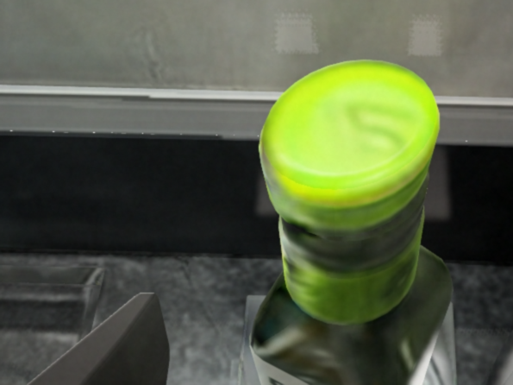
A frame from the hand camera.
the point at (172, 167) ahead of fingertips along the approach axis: 0.157 m
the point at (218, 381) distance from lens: 0.317 m
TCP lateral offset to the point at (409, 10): Right by 0.022 m
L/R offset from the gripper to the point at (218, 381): Left by 0.055 m
